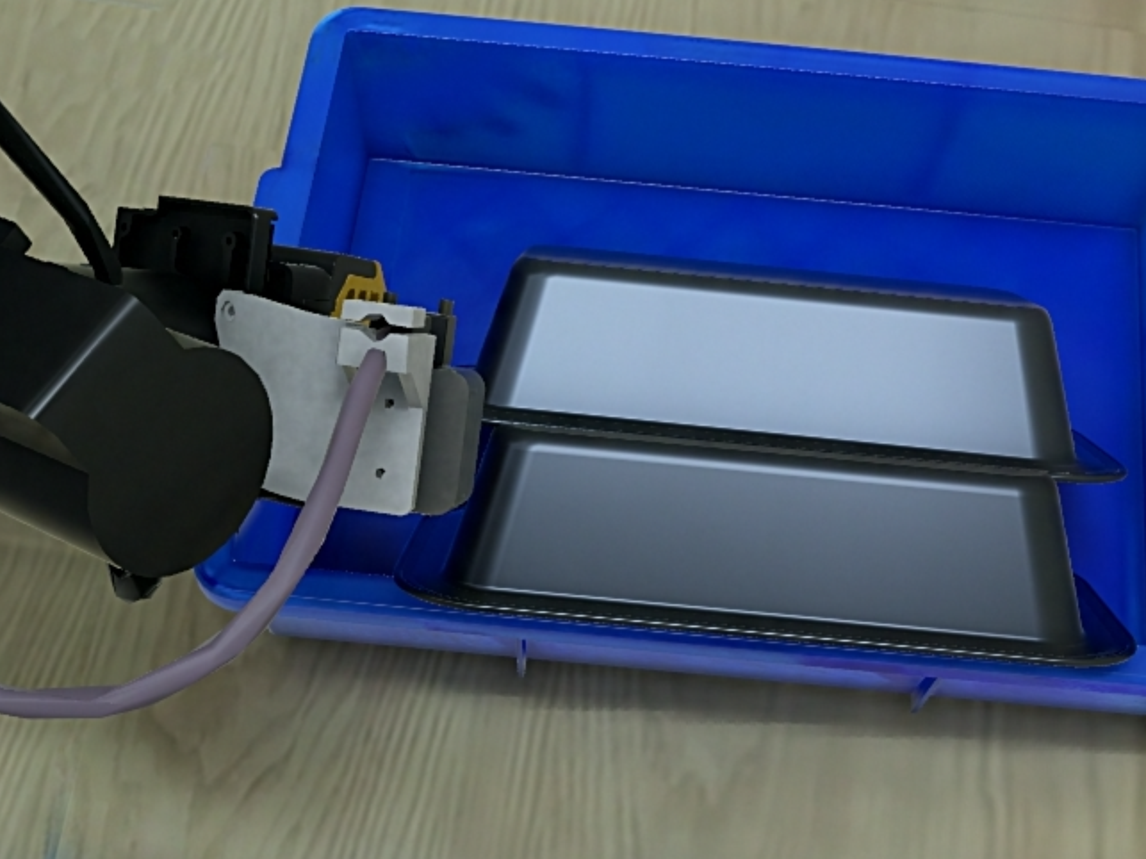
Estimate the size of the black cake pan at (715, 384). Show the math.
Actual span ≈ 20.3 cm
Edge pixels: (486, 332), (1063, 388)
Span in pixels = √((1063 - 486)² + (388 - 332)²) = 580 px
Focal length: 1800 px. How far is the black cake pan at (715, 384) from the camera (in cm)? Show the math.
Depth = focal length · actual span / span in pixels = 1800 · 20.3 / 580 = 63.0 cm
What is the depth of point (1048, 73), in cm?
71.8
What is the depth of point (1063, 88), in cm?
71.5
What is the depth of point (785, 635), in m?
0.586
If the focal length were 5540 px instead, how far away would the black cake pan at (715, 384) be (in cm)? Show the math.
Depth = focal length · actual span / span in pixels = 5540 · 20.3 / 580 = 193.9 cm
